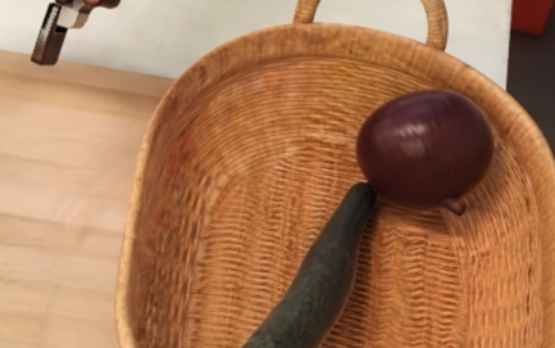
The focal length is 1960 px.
Q: the camera and the dark green cucumber at (303, 320) more than 0.5 m apart?
A: Yes
B: No
A: A: Yes
Q: the camera and point (527, 14) more than 3 m apart?
A: Yes
B: No
A: B: No
Q: the camera and point (207, 50) more than 0.9 m apart?
A: Yes
B: No
A: A: Yes
